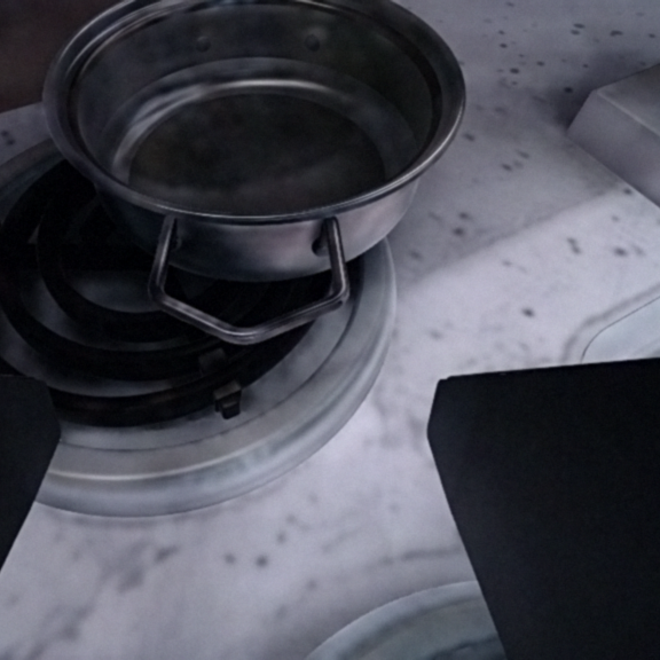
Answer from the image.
Should the TCP slide left or right to align with the spot at pixel (430, 15)? -> right
Should the TCP slide left or right to align with the spot at pixel (332, 297)? -> right
From the tips of the fingers, how far forward along the approach axis is the silver metal pot at (252, 148)? Measure in cm. Leave out the unit. -> 10.0
